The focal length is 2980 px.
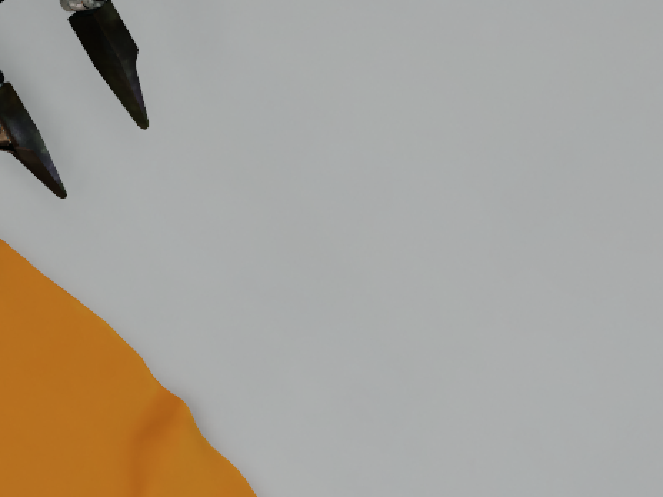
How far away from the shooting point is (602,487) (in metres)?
1.43

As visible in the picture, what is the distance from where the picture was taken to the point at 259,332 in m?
1.41

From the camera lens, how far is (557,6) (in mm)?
1529

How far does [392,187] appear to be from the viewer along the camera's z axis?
1458 mm

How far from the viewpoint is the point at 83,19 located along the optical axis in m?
1.31

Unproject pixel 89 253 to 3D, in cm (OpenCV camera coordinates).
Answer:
(-11.4, 0.2, 139.5)

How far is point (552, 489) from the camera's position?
1420 mm

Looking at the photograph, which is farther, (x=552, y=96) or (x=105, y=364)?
(x=552, y=96)

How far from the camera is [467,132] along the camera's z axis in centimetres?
148.3

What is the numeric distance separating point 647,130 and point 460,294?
146mm

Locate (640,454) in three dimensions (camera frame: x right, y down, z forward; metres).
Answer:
(0.149, 0.100, 1.441)

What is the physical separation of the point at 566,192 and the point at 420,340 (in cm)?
11.8

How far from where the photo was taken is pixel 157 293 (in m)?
1.40

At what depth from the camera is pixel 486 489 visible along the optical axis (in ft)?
4.62

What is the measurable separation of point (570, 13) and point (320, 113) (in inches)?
6.08

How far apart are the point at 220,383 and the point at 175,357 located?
0.03 m

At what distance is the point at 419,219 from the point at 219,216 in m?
0.10

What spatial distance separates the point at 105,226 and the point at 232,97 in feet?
0.32

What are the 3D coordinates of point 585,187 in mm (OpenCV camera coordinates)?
(127, -30, 1491)
